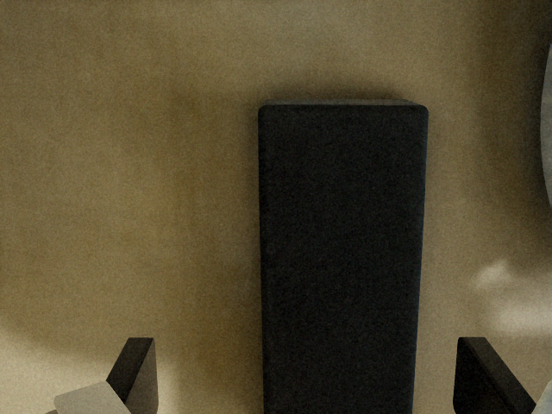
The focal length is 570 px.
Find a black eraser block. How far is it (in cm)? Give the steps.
Position in the image: (354, 182)
Edges: (260, 256), (421, 256)
Size in pixels = 421 - 260 = 161 px
Real size ≈ 4.9 cm
Depth = focal length × real size / size in pixels = 570 × 4.9 / 161 = 17.3 cm
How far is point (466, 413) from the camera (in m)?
0.144
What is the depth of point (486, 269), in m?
0.204
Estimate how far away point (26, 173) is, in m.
0.197
